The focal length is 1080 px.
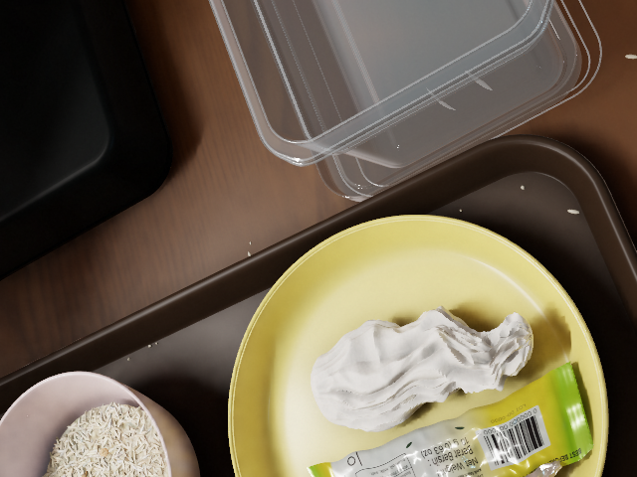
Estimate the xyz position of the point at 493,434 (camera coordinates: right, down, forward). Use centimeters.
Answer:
(7.8, 8.7, 48.0)

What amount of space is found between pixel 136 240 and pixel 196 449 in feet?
0.40

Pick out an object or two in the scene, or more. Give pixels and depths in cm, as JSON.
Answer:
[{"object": "crumpled white napkin", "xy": [369, 361], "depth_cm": 50.2}]

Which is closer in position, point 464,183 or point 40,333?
point 464,183

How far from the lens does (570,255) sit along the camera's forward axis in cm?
49.2

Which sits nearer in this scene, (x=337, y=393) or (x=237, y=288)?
(x=337, y=393)

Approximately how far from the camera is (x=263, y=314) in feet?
1.74

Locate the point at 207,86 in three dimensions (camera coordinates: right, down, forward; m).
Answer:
(-0.062, -0.084, 0.601)

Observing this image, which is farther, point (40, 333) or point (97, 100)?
point (40, 333)

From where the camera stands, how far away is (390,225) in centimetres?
51.0

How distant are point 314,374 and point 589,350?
0.13 m

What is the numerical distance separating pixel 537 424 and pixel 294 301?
135 millimetres

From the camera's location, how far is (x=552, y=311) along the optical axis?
0.48 meters

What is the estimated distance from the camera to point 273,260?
54.5cm

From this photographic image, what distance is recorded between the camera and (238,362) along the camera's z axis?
1.739 feet

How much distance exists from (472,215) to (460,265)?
0.03 meters

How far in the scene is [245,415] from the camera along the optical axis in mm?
532

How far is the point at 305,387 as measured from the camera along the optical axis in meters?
0.53
